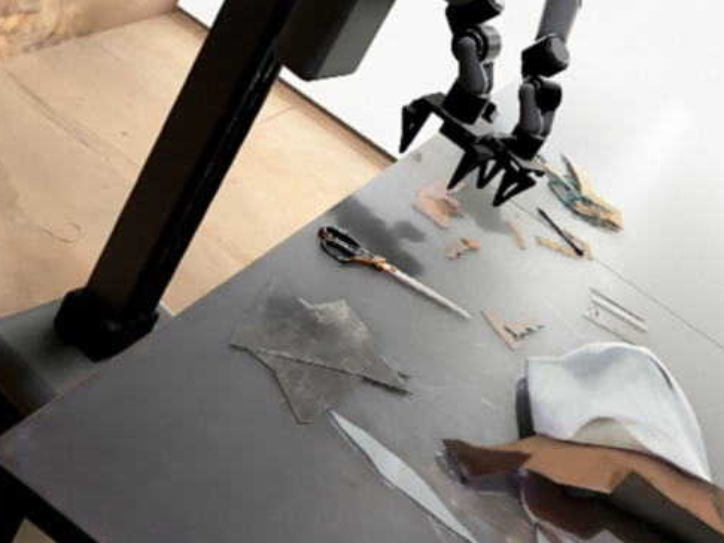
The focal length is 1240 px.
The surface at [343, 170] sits 4.07m from the camera.
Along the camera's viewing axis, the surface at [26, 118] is 3.35m out.
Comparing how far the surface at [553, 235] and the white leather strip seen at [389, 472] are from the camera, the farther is the surface at [553, 235].
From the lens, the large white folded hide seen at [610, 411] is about 1.66m away.
